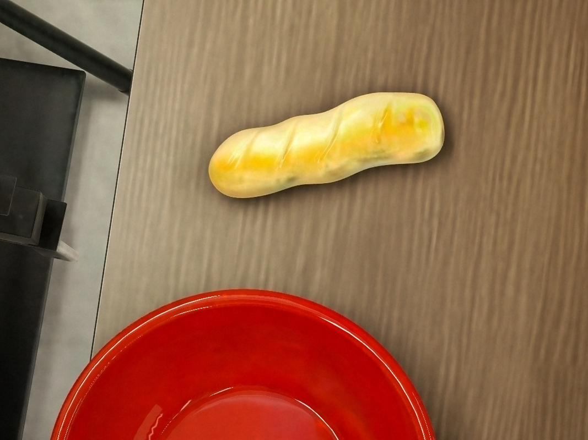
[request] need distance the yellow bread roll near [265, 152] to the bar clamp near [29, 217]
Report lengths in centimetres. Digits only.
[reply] 12.2
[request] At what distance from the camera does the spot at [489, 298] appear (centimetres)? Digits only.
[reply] 117.4
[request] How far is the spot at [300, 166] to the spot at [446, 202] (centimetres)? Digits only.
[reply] 6.6
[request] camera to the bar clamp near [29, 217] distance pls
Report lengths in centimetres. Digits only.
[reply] 121.9
